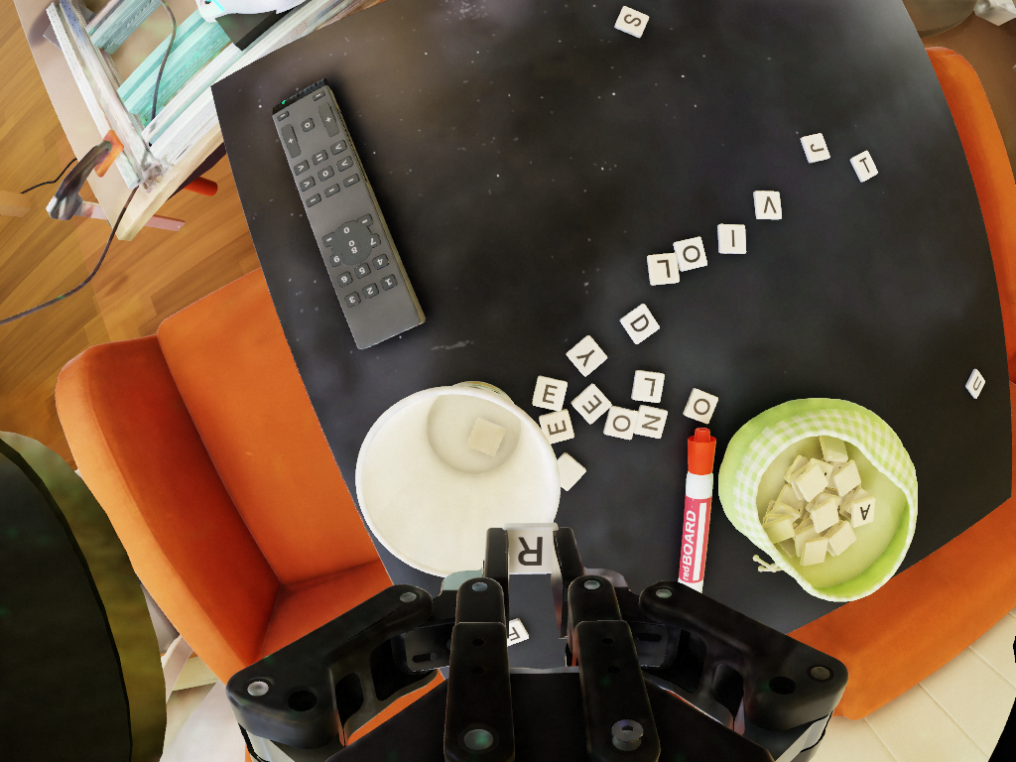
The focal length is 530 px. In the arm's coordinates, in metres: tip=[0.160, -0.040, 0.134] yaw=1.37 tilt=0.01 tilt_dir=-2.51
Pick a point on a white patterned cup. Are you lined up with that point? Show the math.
White patterned cup: at (453, 486)
Spot straight below the gripper: (522, 442)
Gap right in the picture ≈ -0.041 m
Gap up in the picture ≈ -0.025 m
Picture right, in the arm's axes = (cos(yaw), sin(yaw)) = (cos(1.37), sin(1.37)) = (0.199, 0.980)
Picture up, in the arm's axes = (-sin(yaw), cos(yaw)) = (-0.980, 0.199)
Move = gap right × picture right + gap up × picture up = -0.041 × (0.199, 0.980) + (-0.025) × (-0.980, 0.199) = (0.016, -0.045) m
Goal = tip + move = (0.160, -0.040) + (0.016, -0.045) = (0.176, -0.085) m
Length of the move = √(0.016² + (-0.045)²) = 0.048 m
Lined up (within 0.02 m)? 0.048 ≥ 0.02, so no
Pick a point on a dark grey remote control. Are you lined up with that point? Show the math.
Dark grey remote control: at (392, 297)
Spot straight below the gripper: (522, 442)
Gap right in the picture ≈ -0.075 m
Gap up in the picture ≈ 0.087 m
Picture right, in the arm's axes = (cos(yaw), sin(yaw)) = (cos(1.37), sin(1.37)) = (0.199, 0.980)
Picture up, in the arm's axes = (-sin(yaw), cos(yaw)) = (-0.980, 0.199)
Move = gap right × picture right + gap up × picture up = -0.075 × (0.199, 0.980) + 0.087 × (-0.980, 0.199) = (-0.100, -0.056) m
Goal = tip + move = (0.160, -0.040) + (-0.100, -0.056) = (0.060, -0.096) m
Length of the move = √((-0.100)² + (-0.056)²) = 0.115 m
Lined up (within 0.02 m)? 0.115 ≥ 0.02, so no
